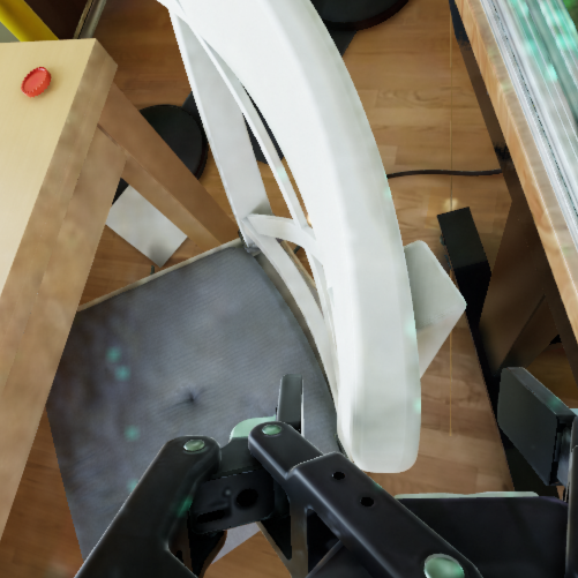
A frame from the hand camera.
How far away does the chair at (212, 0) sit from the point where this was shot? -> It's roughly 11.6 in from the lens.
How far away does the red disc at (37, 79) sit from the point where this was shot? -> I'd estimate 19.6 in.
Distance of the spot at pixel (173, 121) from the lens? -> It's 55.0 in away.
